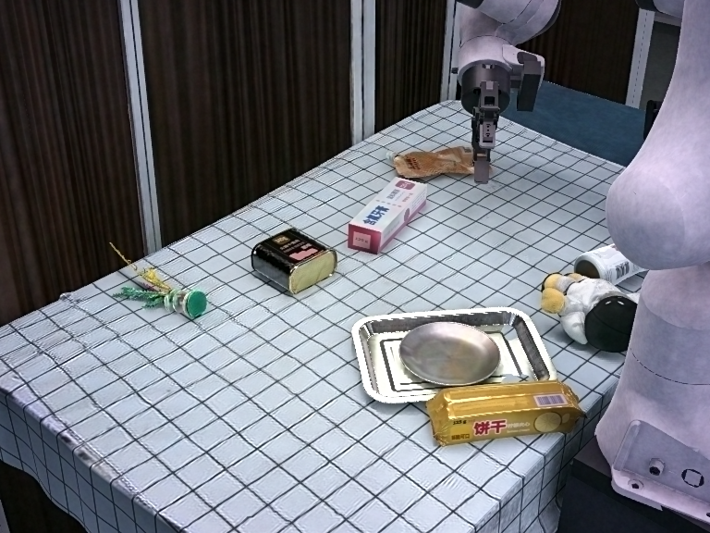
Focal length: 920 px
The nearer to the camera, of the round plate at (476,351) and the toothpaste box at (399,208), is the round plate.
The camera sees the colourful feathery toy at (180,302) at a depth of 1.29 metres.
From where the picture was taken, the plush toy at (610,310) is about 1.20 metres away.
